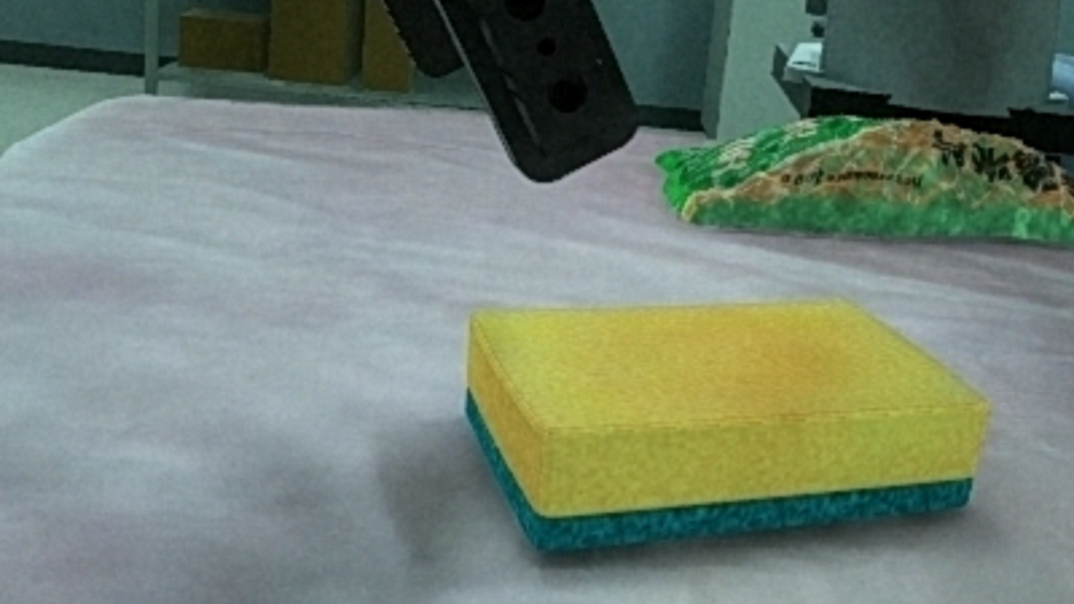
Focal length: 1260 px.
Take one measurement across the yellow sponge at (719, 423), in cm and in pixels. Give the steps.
Physical size ≈ 11.4 cm
Opposite edges: (473, 431), (990, 415)
Size in pixels = √((990 - 473)² + (431 - 415)²) = 517 px
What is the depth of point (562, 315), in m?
0.300
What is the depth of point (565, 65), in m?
0.195
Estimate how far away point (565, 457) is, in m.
0.240
